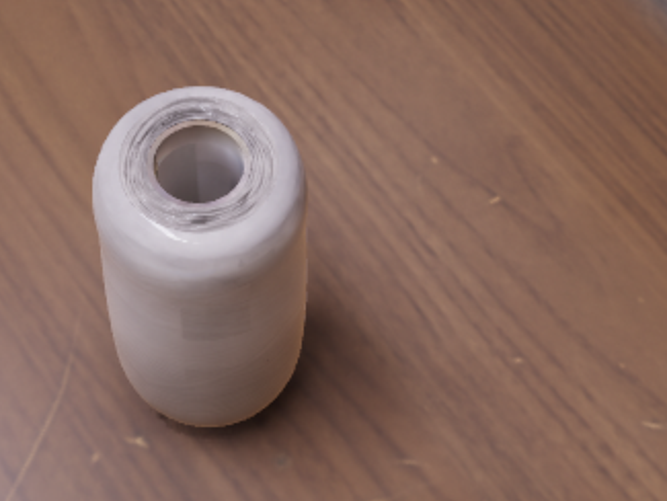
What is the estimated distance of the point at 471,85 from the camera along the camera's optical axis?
477mm

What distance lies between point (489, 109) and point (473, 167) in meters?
0.022

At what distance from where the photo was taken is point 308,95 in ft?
1.549

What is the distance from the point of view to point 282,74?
47.5 centimetres

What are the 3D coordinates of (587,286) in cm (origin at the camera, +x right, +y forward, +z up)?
(7.5, 44.4, -1.1)

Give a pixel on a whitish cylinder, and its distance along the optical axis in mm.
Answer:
(171, 251), 329 mm

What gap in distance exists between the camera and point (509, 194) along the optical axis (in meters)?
0.458

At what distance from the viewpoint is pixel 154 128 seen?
342mm

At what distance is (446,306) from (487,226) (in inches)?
1.18

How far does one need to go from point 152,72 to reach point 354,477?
14.6cm

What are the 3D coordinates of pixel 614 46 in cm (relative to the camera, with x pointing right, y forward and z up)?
(9.0, 48.7, 6.5)

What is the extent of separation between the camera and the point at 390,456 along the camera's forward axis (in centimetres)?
41.6

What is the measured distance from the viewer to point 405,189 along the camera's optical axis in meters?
0.457

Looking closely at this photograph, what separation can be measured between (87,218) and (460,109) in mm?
120

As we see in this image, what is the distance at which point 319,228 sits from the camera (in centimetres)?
45.0
